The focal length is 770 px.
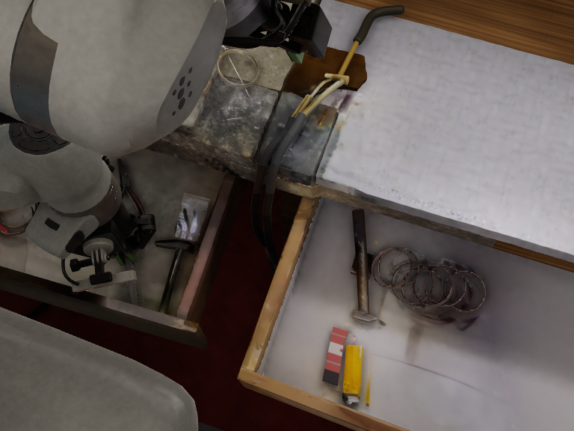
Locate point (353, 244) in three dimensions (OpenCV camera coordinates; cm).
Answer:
(10.0, 4.4, 116.6)

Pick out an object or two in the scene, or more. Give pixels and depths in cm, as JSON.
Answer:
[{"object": "hammer", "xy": [183, 248], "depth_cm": 120.6}, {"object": "yellow disposable lighter", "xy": [351, 364], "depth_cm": 109.8}, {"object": "small plastic packet", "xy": [187, 216], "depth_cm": 123.8}]

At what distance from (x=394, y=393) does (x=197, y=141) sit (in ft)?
1.481

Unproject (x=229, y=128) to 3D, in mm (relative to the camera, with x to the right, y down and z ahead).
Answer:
(-81, -123, 1093)

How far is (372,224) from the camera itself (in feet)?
3.854

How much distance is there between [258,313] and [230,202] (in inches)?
31.40

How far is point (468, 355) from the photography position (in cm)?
110.6

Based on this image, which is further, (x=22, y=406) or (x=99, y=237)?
(x=99, y=237)

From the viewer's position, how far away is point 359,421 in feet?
3.313

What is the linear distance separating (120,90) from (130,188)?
0.898 m

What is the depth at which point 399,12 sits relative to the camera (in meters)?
1.181

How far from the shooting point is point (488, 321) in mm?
1119

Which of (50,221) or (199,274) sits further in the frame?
(199,274)

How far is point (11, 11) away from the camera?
37.1 cm

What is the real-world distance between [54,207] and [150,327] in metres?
0.249

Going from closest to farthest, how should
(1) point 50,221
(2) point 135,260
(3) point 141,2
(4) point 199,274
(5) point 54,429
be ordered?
(3) point 141,2 < (5) point 54,429 < (1) point 50,221 < (4) point 199,274 < (2) point 135,260

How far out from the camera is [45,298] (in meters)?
1.174

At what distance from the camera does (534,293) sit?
1129mm
